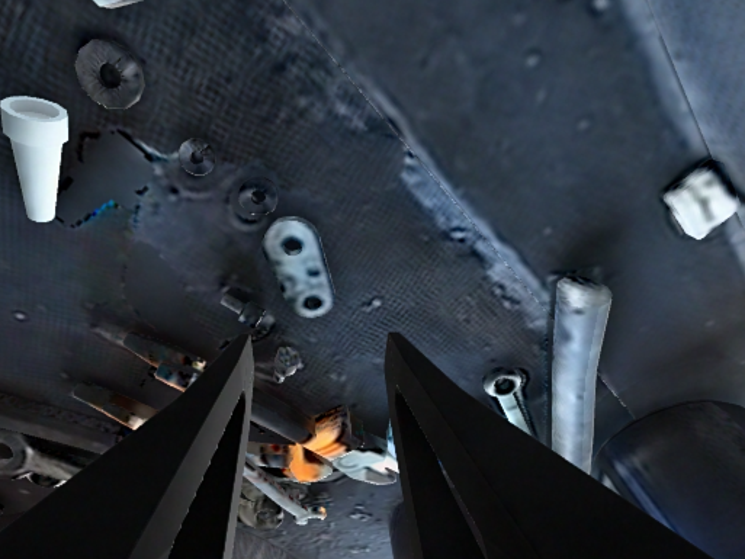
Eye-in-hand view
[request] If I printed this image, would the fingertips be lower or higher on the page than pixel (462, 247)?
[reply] The fingertips are lower in the image.
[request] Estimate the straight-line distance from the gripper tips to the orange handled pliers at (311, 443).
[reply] Something like 0.097m.
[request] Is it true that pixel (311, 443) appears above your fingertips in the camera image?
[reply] No.
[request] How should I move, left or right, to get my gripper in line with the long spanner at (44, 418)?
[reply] The answer is left.
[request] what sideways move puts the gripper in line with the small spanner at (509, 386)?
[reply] Something like 0.091m to the right.
